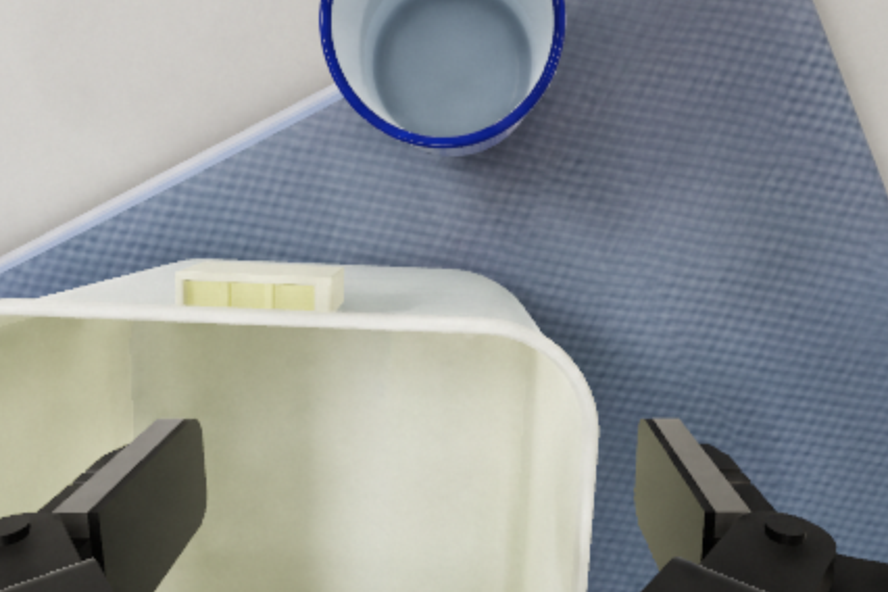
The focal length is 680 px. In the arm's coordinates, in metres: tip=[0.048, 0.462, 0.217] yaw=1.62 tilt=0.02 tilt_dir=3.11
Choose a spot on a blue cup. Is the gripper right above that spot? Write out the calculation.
Blue cup: at (420, 38)
Going straight down, the gripper lands at: (445, 294)
Offset right in the picture ≈ -0.010 m
Offset up in the picture ≈ 0.109 m
Picture right, in the arm's axes = (cos(yaw), sin(yaw)) = (cos(1.62), sin(1.62)) = (-0.049, 0.999)
Picture up, in the arm's axes = (-sin(yaw), cos(yaw)) = (-0.999, -0.049)
Move = offset right × picture right + offset up × picture up = -0.010 × (-0.049, 0.999) + 0.109 × (-0.999, -0.049) = (-0.108, -0.015) m
New position = tip + move = (0.048, 0.462) + (-0.108, -0.015) = (-0.060, 0.447) m
Distance to move = √((-0.108)² + (-0.015)²) = 0.109 m
Lined up (within 0.02 m)? 0.109 ≥ 0.02, so no
